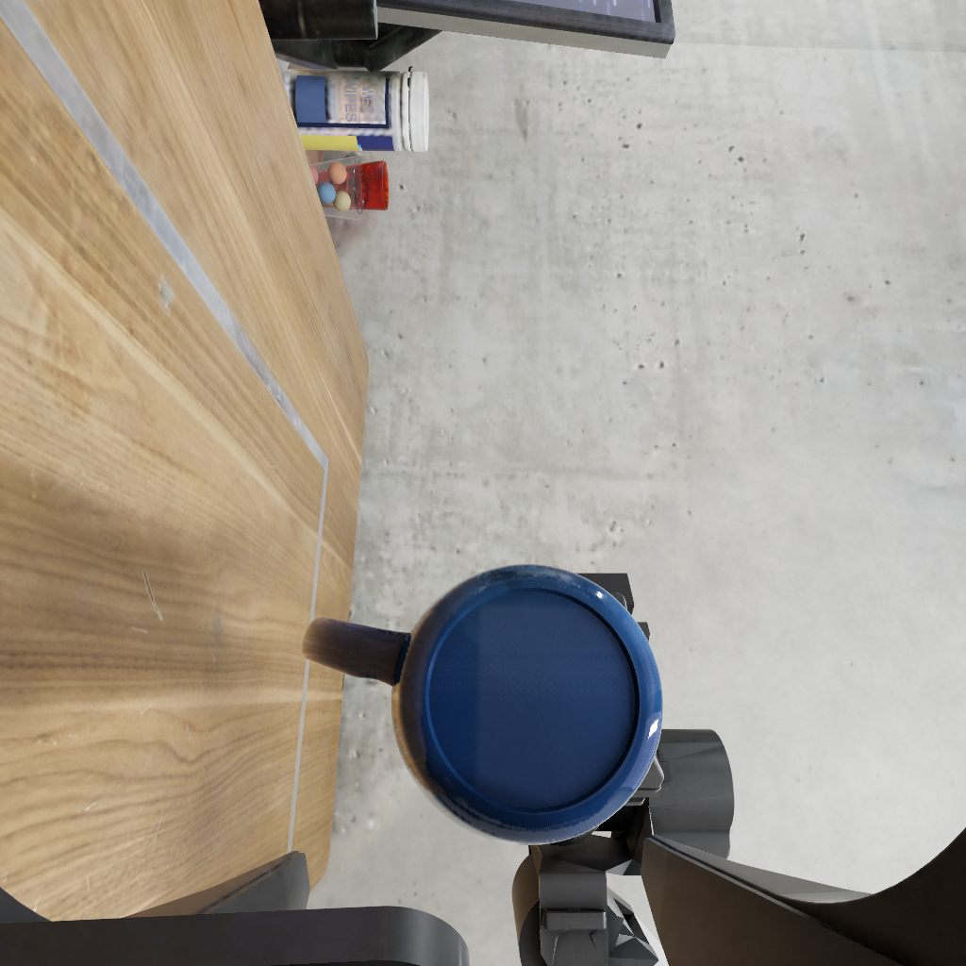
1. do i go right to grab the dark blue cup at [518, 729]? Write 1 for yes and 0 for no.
1
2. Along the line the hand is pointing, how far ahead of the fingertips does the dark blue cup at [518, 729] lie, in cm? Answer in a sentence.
For the fingertips to be even with the dark blue cup at [518, 729], the arm must advance 2.6 cm.
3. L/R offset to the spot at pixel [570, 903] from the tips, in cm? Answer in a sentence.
The TCP must translate sideways to align with the spot at pixel [570, 903], by 5.2 cm to the right.
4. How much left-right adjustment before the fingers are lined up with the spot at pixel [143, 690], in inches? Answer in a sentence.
Relative to the jaws, the side-to-side position of the spot at pixel [143, 690] is 7.0 in to the left.
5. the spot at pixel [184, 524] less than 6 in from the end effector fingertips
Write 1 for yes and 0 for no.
0
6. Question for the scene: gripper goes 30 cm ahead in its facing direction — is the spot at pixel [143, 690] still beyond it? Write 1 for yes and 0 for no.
0
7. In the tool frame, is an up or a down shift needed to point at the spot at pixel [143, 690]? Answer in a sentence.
For pointing at the spot at pixel [143, 690], the required vertical shift in the end effector's frame is down.
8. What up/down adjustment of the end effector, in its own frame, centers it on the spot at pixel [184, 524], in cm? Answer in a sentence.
The TCP, moving up or down in the gripper frame to center on the spot at pixel [184, 524], needs to go 4.1 cm down.
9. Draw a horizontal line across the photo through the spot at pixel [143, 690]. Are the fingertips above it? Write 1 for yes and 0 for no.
0.
